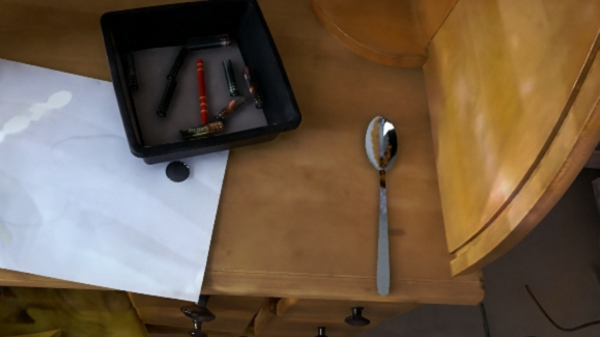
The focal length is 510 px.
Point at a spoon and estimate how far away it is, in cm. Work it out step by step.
Position in the image: (382, 138)
Opposite edges: (381, 116), (381, 295)
Size in the image = 295 - 116 = 179 px
Real size ≈ 20.0 cm
Depth = focal length × real size / size in the image = 510 × 20.0 / 179 = 57.0 cm
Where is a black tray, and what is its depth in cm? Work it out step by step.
Position in the image: (158, 55)
Opposite edges: (114, 91), (280, 58)
Size in the image = √((280 - 114)² + (91 - 58)²) = 169 px
Real size ≈ 17.4 cm
Depth = focal length × real size / size in the image = 510 × 17.4 / 169 = 52.5 cm
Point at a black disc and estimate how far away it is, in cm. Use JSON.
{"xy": [178, 169], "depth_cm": 52.1}
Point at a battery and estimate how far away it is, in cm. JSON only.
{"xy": [206, 43], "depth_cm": 57.5}
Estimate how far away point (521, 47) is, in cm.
43.8
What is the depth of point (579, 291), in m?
1.417
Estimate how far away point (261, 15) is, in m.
0.559
